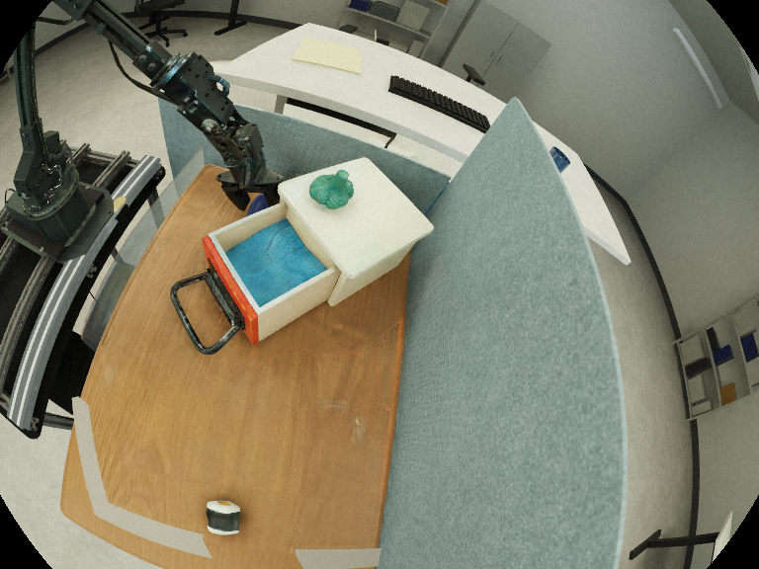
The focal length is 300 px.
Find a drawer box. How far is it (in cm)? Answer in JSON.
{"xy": [393, 219], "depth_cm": 37.7}
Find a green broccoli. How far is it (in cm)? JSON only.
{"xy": [325, 187], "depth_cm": 32.6}
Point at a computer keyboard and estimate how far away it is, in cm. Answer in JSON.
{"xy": [406, 92], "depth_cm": 73.2}
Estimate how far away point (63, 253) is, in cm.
26.0
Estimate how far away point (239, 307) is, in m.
0.285
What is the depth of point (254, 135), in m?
0.282
